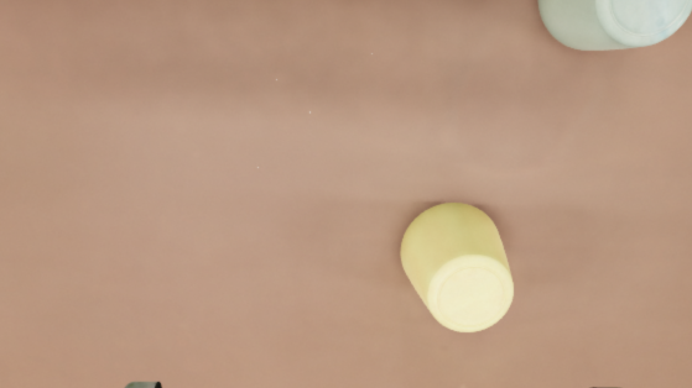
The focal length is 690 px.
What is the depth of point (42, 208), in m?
0.513
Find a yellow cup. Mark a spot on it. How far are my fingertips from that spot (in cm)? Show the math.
Where the fingertips would meet: at (364, 384), depth ≈ 15.2 cm
Yellow cup: at (461, 253), depth ≈ 45.0 cm
Ahead = object depth - fingertip depth = 45.0 - 15.2 = 29.8 cm
Right of the fingertips ≈ 7.5 cm
Down from the fingertips ≈ -3.9 cm
Distance = sqrt(ahead^2 + right^2 + down^2) = sqrt(29.8^2 + 7.5^2 + (-3.9)^2) = 31.0 cm
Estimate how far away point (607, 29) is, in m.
0.392
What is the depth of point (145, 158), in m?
0.500
